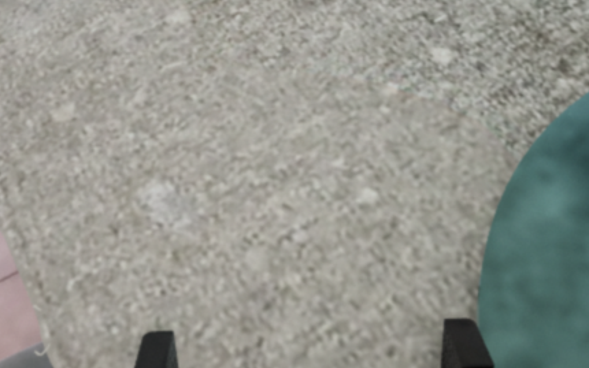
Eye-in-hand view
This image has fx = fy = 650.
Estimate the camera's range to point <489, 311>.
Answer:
From the lens, point <489, 311> is about 173 millimetres away.
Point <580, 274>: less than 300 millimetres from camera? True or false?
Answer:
true
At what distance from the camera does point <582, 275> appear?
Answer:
By my estimate, point <582, 275> is 175 millimetres from the camera.
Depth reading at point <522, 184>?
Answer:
Point <522, 184> sits 190 millimetres from the camera.
